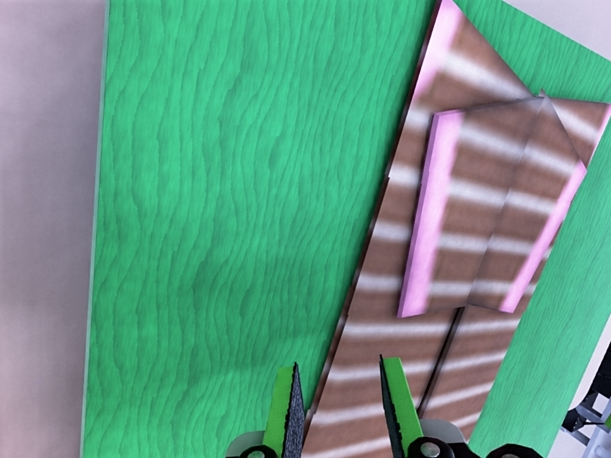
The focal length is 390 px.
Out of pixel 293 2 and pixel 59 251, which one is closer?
pixel 293 2

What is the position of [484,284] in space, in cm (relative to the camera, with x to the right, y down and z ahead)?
(10.4, 3.2, 22.9)

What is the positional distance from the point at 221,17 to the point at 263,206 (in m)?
0.067

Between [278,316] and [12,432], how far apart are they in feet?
0.635

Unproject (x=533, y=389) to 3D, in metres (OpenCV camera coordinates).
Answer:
(0.199, 0.141, 0.345)

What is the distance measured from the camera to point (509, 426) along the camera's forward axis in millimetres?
346

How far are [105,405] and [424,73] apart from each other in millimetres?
185

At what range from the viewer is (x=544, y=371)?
0.344 metres

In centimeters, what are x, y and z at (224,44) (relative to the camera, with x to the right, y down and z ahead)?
(-2.7, -6.1, 13.1)

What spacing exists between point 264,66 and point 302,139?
0.031 m

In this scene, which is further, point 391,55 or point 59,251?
point 59,251

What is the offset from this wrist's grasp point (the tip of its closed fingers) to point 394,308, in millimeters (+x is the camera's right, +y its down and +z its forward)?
(32, -20, 52)

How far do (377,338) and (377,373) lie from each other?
0.023 metres

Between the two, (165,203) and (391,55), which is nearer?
(165,203)

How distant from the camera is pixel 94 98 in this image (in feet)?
0.668

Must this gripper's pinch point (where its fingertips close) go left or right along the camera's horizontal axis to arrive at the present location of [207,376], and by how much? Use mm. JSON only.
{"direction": "left", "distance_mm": 56}

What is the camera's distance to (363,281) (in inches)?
7.41

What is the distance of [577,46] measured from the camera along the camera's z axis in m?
0.222

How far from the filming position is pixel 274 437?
4.59 inches

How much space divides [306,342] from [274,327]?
22 millimetres

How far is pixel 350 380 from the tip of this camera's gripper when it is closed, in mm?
57

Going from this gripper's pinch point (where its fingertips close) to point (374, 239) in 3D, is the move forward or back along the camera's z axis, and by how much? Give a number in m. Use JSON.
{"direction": "forward", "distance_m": 0.032}

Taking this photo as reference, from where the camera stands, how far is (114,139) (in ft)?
0.408

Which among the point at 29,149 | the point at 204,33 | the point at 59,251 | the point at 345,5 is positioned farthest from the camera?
the point at 59,251

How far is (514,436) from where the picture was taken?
0.358 metres

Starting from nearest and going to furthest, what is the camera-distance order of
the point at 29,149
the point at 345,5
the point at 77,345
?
the point at 345,5 → the point at 29,149 → the point at 77,345

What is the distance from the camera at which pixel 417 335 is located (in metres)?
0.222
